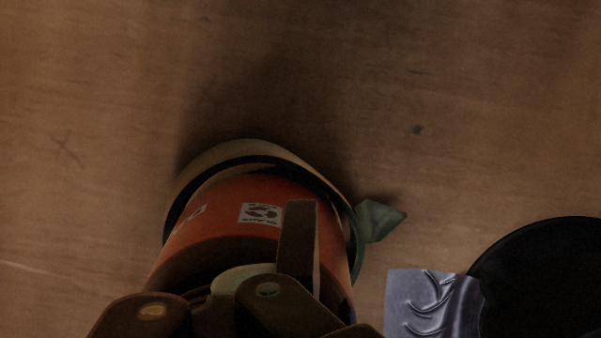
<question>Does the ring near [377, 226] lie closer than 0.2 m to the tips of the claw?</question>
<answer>Yes.</answer>
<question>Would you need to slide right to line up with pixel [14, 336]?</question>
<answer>No.</answer>
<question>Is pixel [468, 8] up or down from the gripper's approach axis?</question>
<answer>Up.</answer>
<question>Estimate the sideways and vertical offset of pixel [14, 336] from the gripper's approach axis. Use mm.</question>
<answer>176 mm to the left, 115 mm down.</answer>
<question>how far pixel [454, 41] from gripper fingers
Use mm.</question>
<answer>140 mm.</answer>
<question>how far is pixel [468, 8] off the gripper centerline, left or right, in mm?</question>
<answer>26 mm to the right.</answer>
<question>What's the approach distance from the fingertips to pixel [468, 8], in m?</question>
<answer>0.14 m.</answer>
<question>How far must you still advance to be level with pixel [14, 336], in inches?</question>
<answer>5 in.</answer>
